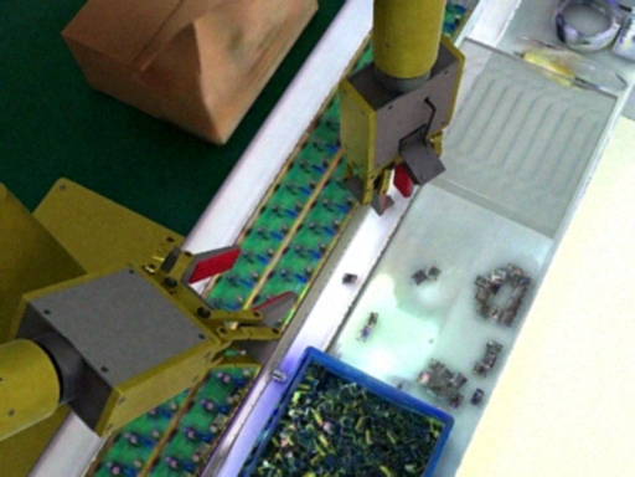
### Figure out the depth difference between the surface at column 273, row 111 and the closer blue tray located at column 413, row 404
Tell me briefly.
191mm more distance.

### How much is the distance from the blue tray located at column 413, row 404 to the surface at column 273, row 111? Tell me briefly.
377mm or so.

### distance from camera to the surface at column 98, row 154? Tell me briefly.
The depth is 1677mm.

